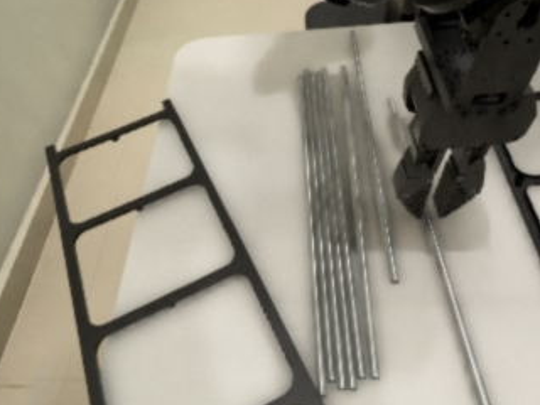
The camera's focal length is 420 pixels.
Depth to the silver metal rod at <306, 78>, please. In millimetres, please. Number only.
599

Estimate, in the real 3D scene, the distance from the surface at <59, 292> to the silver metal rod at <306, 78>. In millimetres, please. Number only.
919

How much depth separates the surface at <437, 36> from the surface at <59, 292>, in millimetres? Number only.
819

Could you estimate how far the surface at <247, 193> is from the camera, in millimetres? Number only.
511

